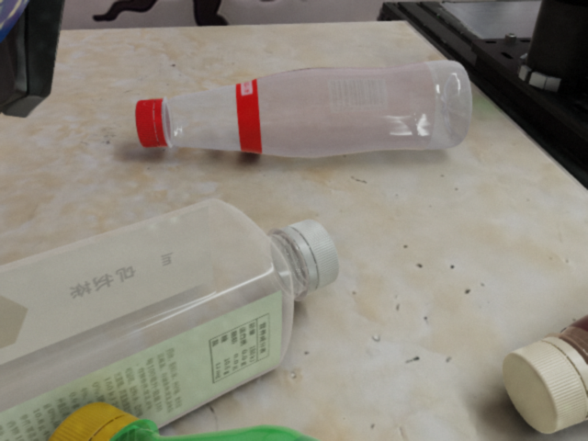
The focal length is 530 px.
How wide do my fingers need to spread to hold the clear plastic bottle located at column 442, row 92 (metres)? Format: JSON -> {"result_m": 0.054}
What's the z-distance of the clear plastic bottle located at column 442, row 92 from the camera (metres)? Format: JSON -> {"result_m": 0.315}
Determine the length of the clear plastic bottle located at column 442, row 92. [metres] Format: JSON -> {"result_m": 0.189}
